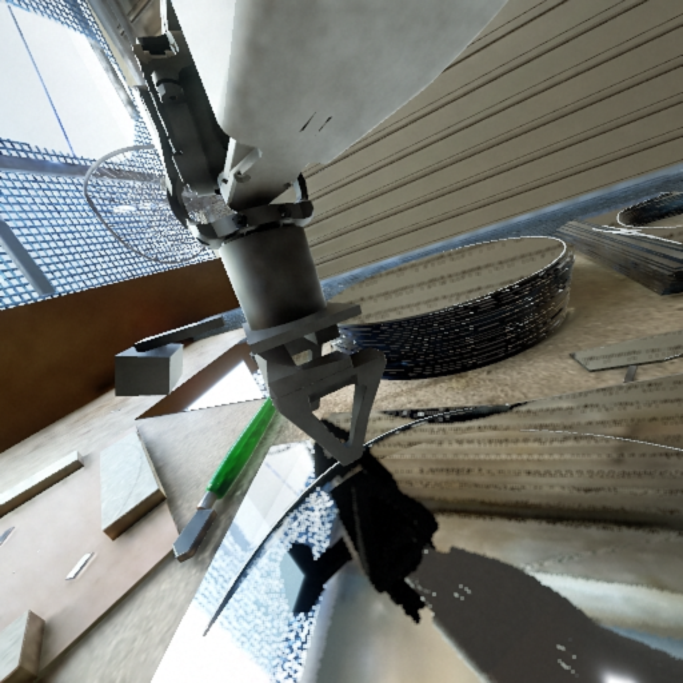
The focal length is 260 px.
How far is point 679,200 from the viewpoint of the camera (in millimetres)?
410

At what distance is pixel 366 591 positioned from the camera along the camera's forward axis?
0.117m

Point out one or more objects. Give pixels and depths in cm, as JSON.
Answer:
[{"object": "mirror scrap", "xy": [592, 360], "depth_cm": 19.9}, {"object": "green glass cutter", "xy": [203, 520], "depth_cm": 17.9}]

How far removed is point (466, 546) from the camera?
4.70 inches

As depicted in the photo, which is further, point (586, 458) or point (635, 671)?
point (586, 458)

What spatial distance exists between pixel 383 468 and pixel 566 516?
9.3 cm

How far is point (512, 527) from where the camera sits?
12.0 cm

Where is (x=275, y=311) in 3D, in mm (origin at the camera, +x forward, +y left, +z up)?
(155, 40, 18)

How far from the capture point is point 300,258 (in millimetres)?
157

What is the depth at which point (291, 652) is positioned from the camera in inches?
4.23

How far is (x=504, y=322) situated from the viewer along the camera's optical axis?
0.225 m

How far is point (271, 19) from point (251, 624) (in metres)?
0.229

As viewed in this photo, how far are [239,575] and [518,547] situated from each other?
0.144 metres

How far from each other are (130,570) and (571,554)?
25.4cm

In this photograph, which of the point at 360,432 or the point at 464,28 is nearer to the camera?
the point at 464,28

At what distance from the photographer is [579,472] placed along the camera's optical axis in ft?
0.428

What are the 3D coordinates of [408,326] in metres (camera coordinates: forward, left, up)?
(0.238, -0.063, 0.014)
